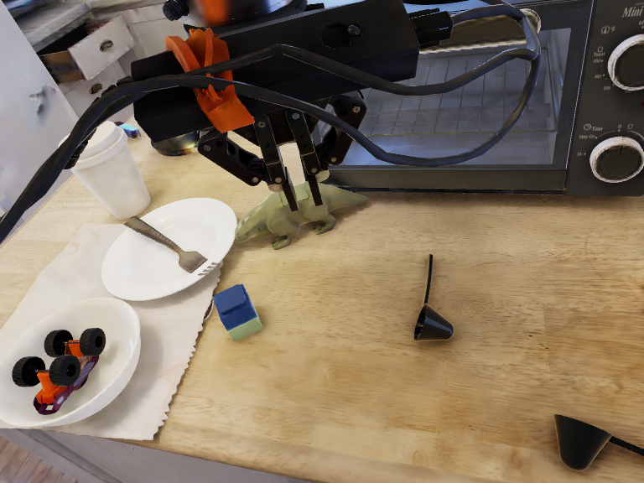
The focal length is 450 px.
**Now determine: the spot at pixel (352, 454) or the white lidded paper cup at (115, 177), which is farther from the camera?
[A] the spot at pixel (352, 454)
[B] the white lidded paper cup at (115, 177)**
[B]

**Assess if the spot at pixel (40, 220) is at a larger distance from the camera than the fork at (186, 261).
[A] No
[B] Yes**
[B]

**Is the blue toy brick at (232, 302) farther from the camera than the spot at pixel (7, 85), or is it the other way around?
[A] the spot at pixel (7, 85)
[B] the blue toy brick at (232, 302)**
[A]

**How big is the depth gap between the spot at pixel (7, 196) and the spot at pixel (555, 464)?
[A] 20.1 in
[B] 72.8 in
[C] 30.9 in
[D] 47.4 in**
[D]

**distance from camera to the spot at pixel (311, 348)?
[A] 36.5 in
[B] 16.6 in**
[B]

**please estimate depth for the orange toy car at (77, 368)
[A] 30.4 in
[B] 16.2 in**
[B]

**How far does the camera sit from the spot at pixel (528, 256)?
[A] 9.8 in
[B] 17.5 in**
[B]

